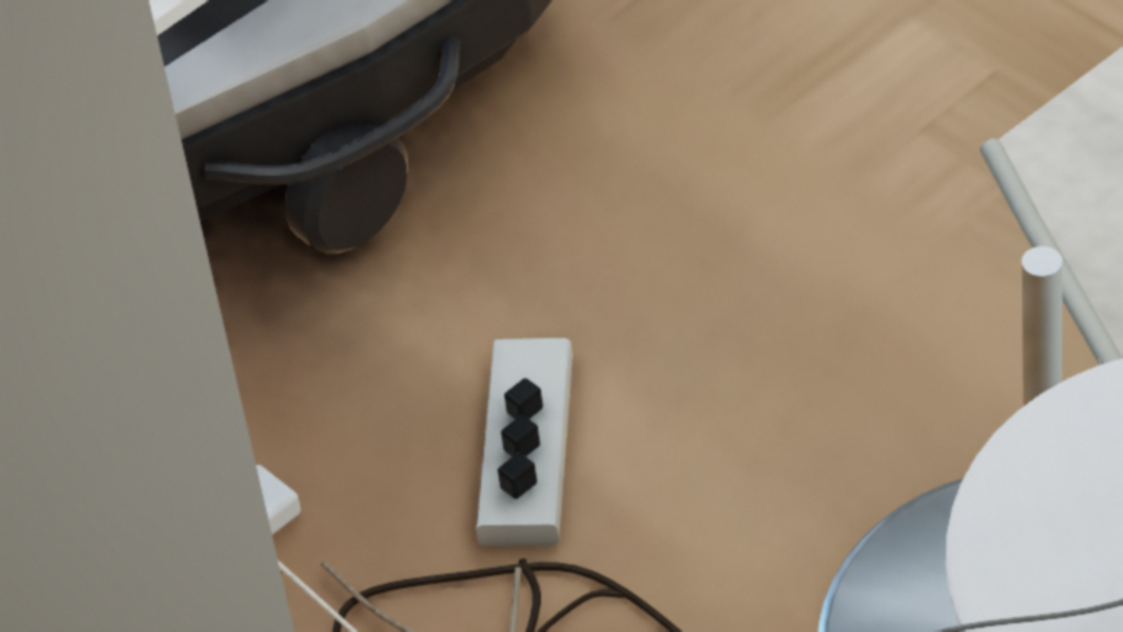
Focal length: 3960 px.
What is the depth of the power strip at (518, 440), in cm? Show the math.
True size ≈ 7.7 cm
Endpoints: (484, 438), (565, 444)
Size in pixels = √((565 − 484)² + (444 − 438)²) = 81 px
Depth = focal length × true size ÷ size in pixels = 3960 × 7.7 ÷ 81 = 376.4 cm
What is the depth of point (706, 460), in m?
3.698
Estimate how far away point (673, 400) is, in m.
3.752
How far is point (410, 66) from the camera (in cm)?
383.1
